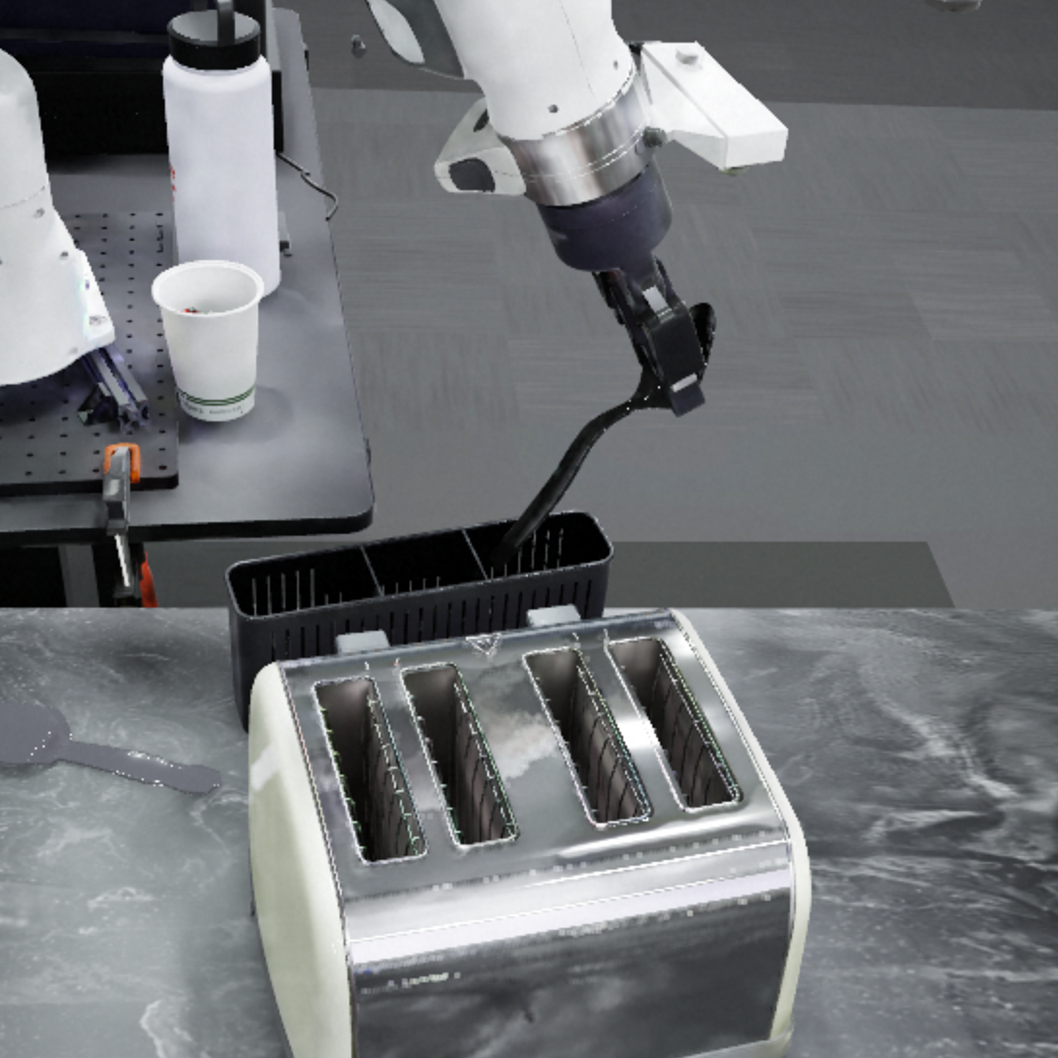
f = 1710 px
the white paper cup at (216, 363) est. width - 0.07 m
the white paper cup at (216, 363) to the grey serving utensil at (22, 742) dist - 0.39 m
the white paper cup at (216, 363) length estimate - 0.13 m
